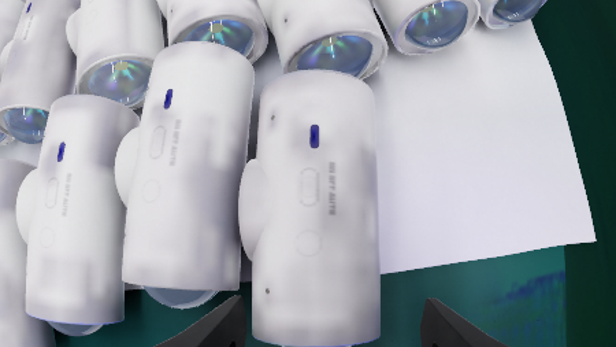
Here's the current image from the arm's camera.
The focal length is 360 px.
Q1. 0.062 m forward along the gripper axis — would that still leave it short of the surface at x=85, y=154?
(A) No
(B) Yes
A1. (A)

Q2. Which way is the surface at x=512, y=253 from the fingertips, left or right, and how far?
(A) left: 0.087 m
(B) right: 0.087 m
A2. (B)

Q3. lateral offset of the surface at x=85, y=154 from the gripper fingers?
(A) left: 0.102 m
(B) right: 0.102 m
A3. (A)

Q4. In gripper-forward terms, how far away is the surface at x=512, y=253 from the tips?
(A) 0.091 m
(B) 0.050 m
A4. (B)

Q5. In camera terms, does the TCP go up or down to point at the surface at x=85, y=154?
(A) down
(B) up
A5. (B)

